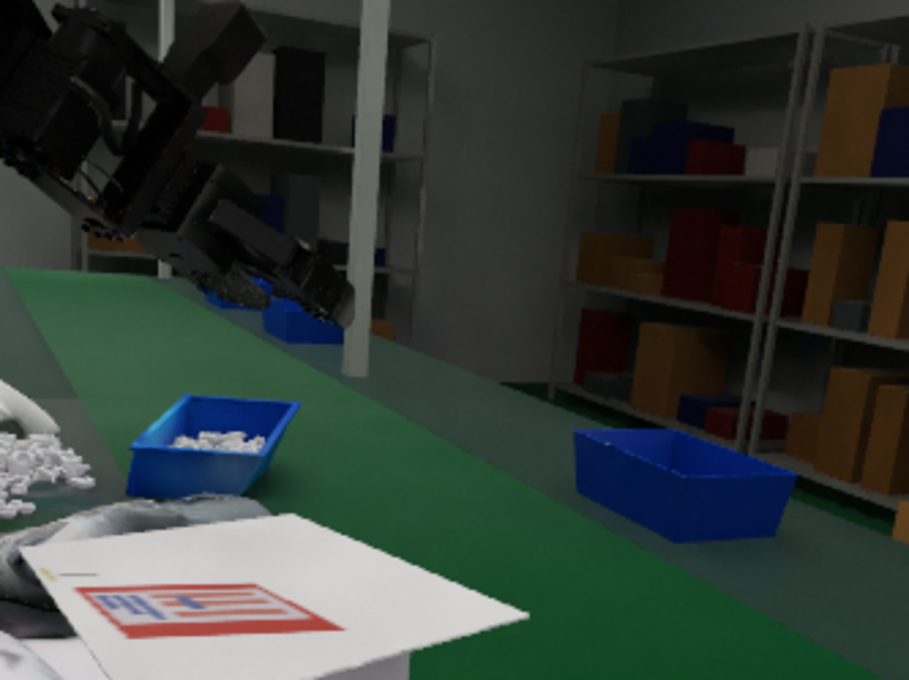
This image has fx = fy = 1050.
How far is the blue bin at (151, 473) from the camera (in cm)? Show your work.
Physical size: about 14.9 cm
Edges: (134, 443), (272, 453)
Apparent size = sqrt((272 - 134)^2 + (453 - 443)^2) = 138 px
Distance from the camera = focal length * physical size / apparent size = 1050 * 14.9 / 138 = 113.4 cm
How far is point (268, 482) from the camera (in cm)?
127.2
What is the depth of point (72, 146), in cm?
61.1
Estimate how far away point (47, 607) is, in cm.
82.2
